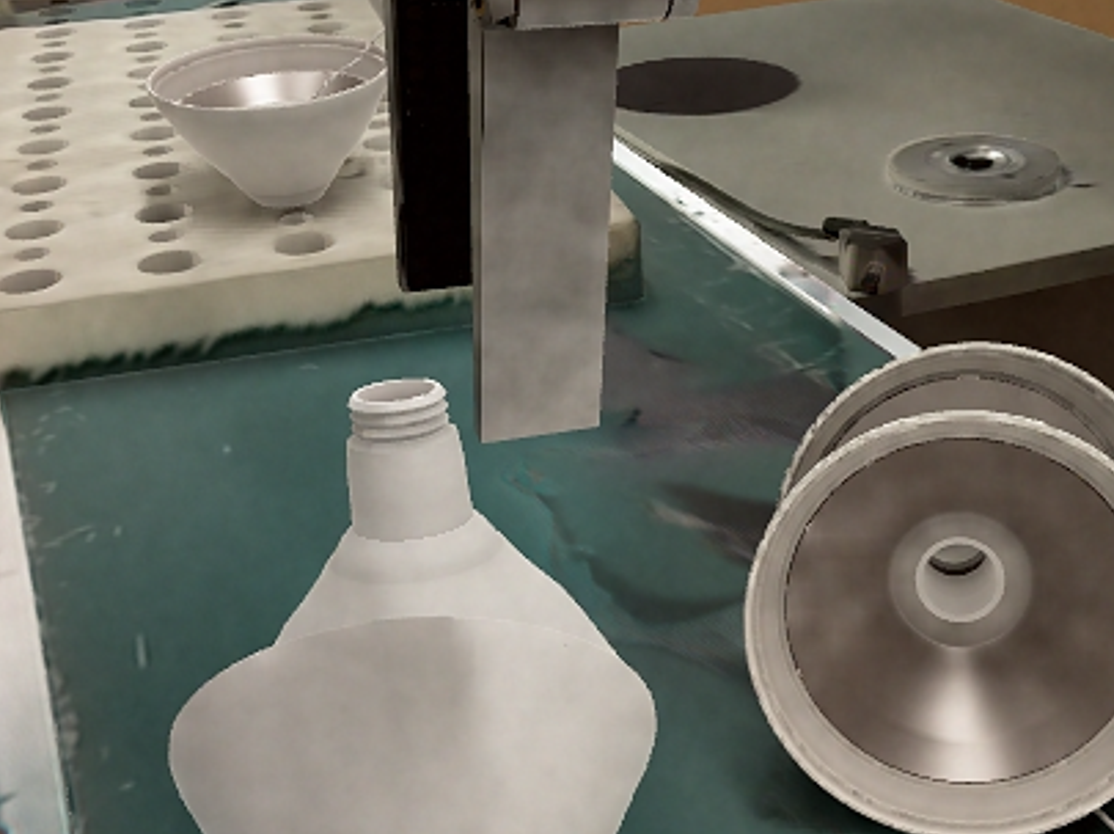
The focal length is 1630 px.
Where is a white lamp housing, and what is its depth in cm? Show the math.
Pixel: (284, 150)
Endpoints: (182, 135), (376, 107)
Span in pixels = √((376 - 182)² + (135 - 107)²) = 196 px
Physical span ≈ 9.2 cm
Depth = focal length · physical span / span in pixels = 1630 · 9.2 / 196 = 76.5 cm
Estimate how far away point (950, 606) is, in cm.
49.3
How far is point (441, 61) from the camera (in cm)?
31.3
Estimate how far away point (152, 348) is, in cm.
73.4
